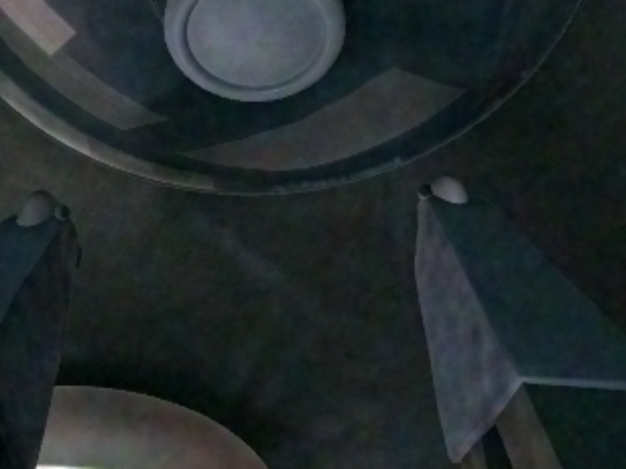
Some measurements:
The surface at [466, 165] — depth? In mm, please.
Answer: 195 millimeters.
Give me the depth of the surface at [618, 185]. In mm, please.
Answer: 202 millimeters.
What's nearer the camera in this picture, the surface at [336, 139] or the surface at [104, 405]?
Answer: The surface at [336, 139].
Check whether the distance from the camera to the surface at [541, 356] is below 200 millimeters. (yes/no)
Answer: Yes.
